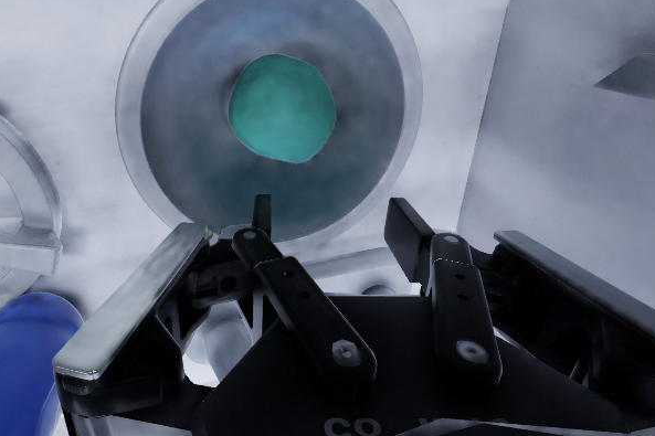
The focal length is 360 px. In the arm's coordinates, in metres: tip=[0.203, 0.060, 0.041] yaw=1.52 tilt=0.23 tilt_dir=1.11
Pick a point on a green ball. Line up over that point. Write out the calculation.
Green ball: pixel (299, 107)
Where the gripper would land: (294, 162)
Offset right in the image ≈ -0.002 m
Offset up in the image ≈ 0.036 m
Image right, in the arm's axes = (cos(yaw), sin(yaw)) = (cos(1.52), sin(1.52)) = (0.051, 0.999)
Image up, in the arm's axes = (-sin(yaw), cos(yaw)) = (-0.999, 0.051)
Move = offset right × image right + offset up × image up = -0.002 × (0.051, 0.999) + 0.036 × (-0.999, 0.051) = (-0.036, 0.000) m
Goal = tip + move = (0.203, 0.060) + (-0.036, 0.000) = (0.167, 0.060) m
Distance to move = √((-0.036)² + 0.000²) = 0.036 m
Lined up already (within 0.02 m)? 0.036 ≥ 0.02, so no
